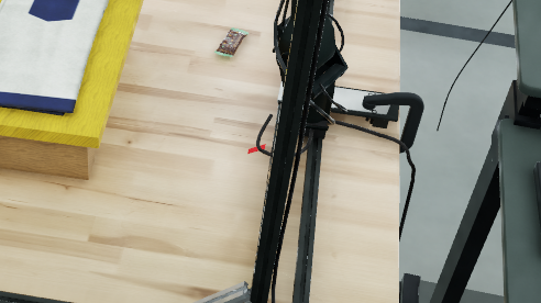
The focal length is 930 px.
In this image, the depth of the surface at <497, 228> is roughly 2.48 meters.
In this image, the depth of the surface at <175, 11> is roughly 1.56 meters.
In this image, the depth of the surface at <28, 115> is roughly 1.19 meters.
